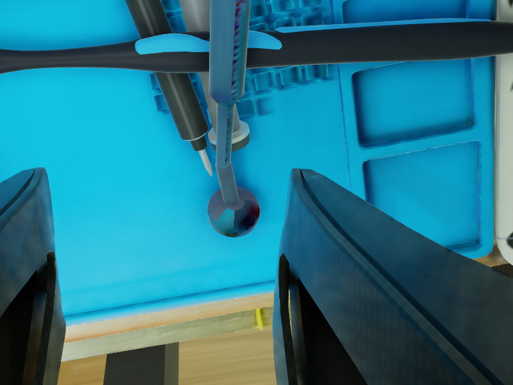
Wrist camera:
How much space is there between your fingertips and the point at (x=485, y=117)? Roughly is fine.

About 7 in.

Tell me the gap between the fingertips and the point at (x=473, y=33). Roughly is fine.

About 6 in.

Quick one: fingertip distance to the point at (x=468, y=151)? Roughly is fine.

About 8 in.

